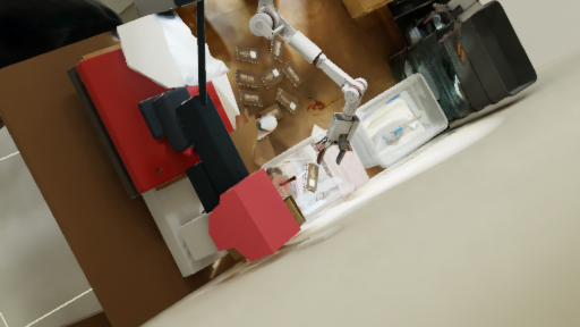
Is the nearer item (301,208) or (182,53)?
(182,53)

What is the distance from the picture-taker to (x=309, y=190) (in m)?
3.219

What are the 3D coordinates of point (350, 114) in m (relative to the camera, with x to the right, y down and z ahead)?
(0.192, -0.156, 3.084)

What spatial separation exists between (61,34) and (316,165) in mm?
931

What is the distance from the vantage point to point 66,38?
3033mm

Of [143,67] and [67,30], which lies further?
[67,30]

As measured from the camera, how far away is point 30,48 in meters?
2.935

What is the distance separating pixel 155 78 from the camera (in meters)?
2.765

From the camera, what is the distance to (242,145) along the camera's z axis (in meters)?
2.830

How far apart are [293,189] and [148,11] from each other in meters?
0.904

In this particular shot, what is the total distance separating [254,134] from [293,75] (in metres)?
0.666

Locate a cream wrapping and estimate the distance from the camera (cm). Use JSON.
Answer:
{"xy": [390, 112], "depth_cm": 351.9}

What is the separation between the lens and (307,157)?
129.32 inches

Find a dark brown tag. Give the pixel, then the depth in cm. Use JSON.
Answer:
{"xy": [249, 55], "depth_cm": 332.3}

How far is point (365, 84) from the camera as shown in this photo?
3.022 metres

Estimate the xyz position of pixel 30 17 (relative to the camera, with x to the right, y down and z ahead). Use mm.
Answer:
(-788, -441, 2953)

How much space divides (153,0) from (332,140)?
952mm

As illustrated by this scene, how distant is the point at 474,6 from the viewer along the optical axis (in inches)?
129.98

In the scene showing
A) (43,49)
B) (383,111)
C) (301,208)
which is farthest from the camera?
(383,111)
